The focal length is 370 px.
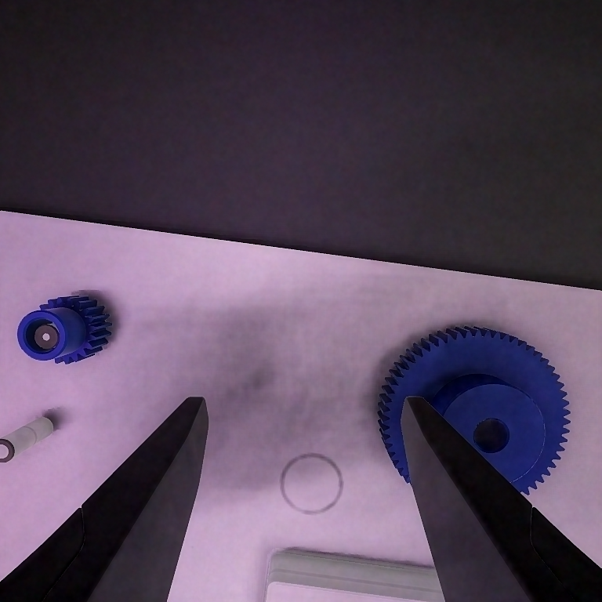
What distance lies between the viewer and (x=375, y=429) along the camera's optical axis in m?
0.135

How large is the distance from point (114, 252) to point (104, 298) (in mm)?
17

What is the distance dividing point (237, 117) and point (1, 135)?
0.087 metres

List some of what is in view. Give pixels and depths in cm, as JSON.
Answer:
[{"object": "small blue gear", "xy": [82, 342], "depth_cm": 12.3}]

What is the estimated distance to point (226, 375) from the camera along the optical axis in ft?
0.441

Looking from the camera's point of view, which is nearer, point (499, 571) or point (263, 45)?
point (499, 571)

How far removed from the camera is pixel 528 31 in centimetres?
13.1

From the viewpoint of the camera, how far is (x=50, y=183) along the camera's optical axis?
0.450ft

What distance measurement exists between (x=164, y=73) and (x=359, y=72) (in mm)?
70

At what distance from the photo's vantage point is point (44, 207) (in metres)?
0.138

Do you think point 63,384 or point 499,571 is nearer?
point 499,571

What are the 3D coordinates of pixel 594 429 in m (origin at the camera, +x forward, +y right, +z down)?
(0.134, 0.106, 0.046)

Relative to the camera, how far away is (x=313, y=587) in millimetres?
125

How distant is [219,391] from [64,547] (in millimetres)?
79

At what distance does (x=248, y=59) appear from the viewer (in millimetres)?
134

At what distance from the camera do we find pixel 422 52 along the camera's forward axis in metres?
0.132

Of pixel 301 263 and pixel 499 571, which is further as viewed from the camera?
pixel 301 263

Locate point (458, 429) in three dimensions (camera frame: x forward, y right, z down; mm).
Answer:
(114, 48, 39)
